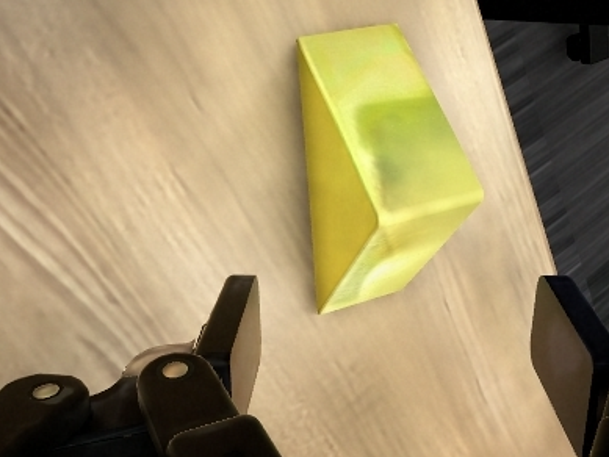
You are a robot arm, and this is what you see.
The yellow triangular block at (414,165): how much farther than pixel (43,428)?
Answer:
4.5 inches
Pixel (215,161): how much farther than pixel (201,356)?
Answer:
4.4 inches
Pixel (417,407): how much farther than pixel (124,118)?
Answer:
3.5 inches
Pixel (526,305): how much farther than pixel (374,197)?
Answer:
4.3 inches
What's the distance between pixel (201,356) and pixel (374,197)?
Answer:
3.9 inches
So how far is the yellow triangular block at (414,165) from pixel (526,305)?
Answer:
5.3 inches
How far would I have to move to get from pixel (215,161) to pixel (124,118) in a straight line?
Answer:
1.3 inches
Find the real distance, not the image one, between pixel (43,428) and pixel (417,407).
Answer:
9.0 inches
